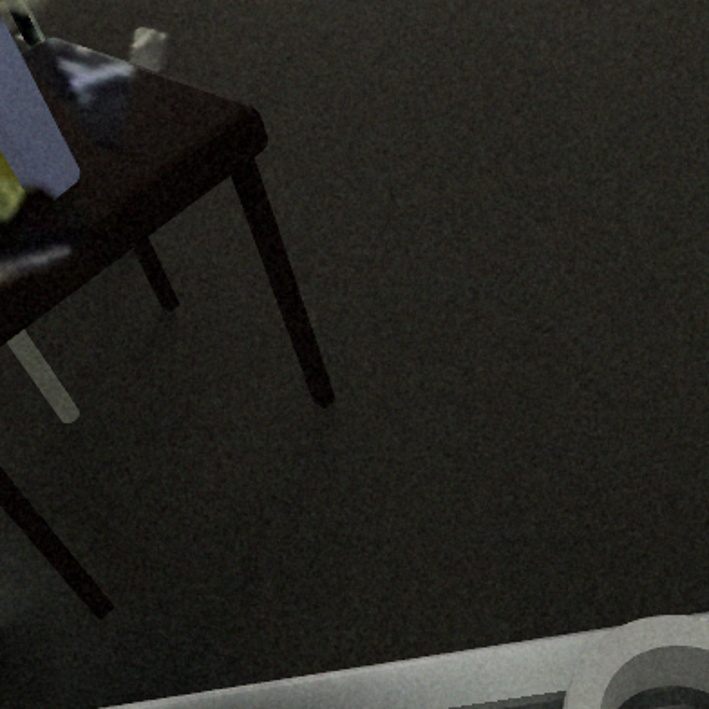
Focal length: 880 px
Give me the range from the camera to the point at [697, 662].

13.2 cm.

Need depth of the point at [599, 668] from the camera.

12.9 cm.

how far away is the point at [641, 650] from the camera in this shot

13.0 cm.

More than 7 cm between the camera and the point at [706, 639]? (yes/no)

Yes.

